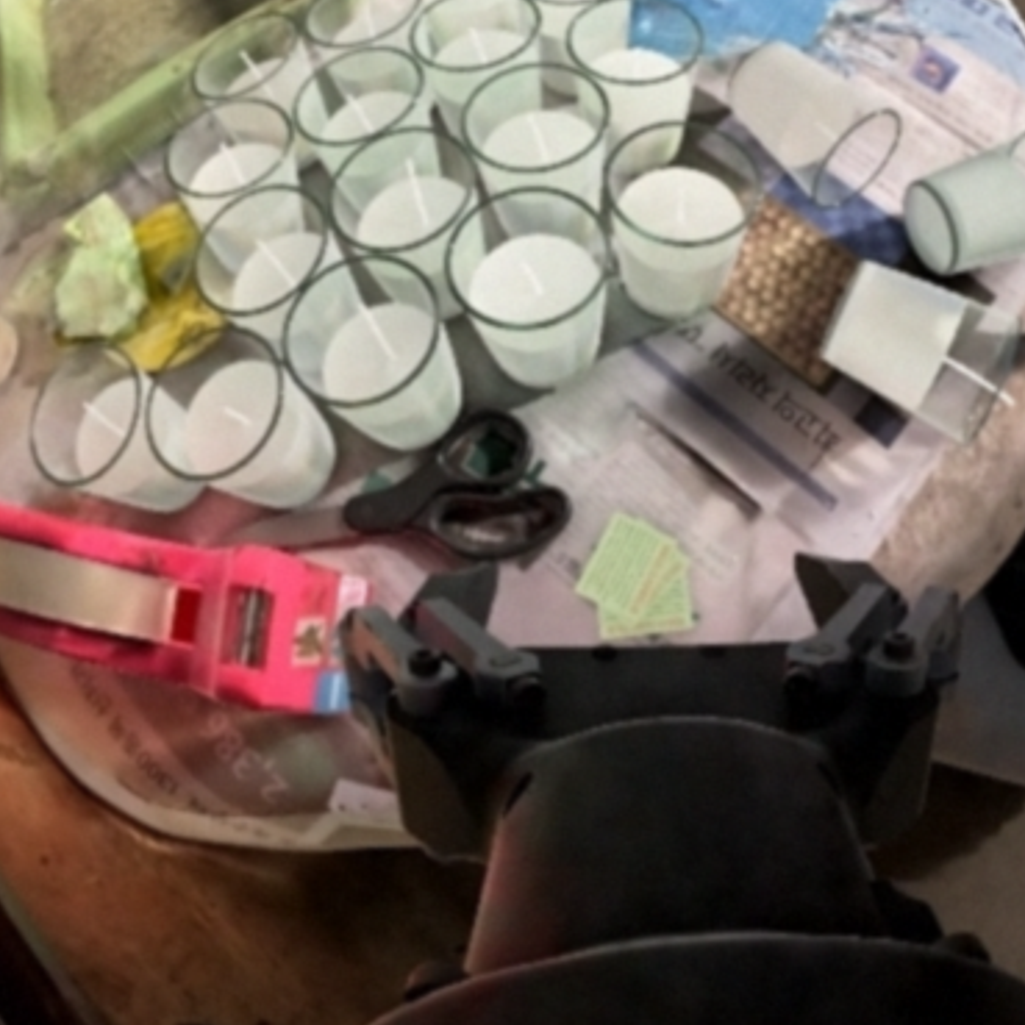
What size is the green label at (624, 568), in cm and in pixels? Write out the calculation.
Physical size ≈ 4.2 cm
Edges: (605, 606), (646, 525)
Apparent size = √((646 − 605)² + (606 − 525)²) = 91 px
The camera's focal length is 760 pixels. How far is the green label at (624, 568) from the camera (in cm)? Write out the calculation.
Distance = focal length × physical size ÷ apparent size = 760 × 4.2 ÷ 91 = 35.1 cm
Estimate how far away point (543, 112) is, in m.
0.370
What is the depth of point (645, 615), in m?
0.339
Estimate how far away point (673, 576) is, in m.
0.342
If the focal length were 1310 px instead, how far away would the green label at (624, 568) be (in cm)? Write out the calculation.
Distance = focal length × physical size ÷ apparent size = 1310 × 4.2 ÷ 91 = 60.5 cm
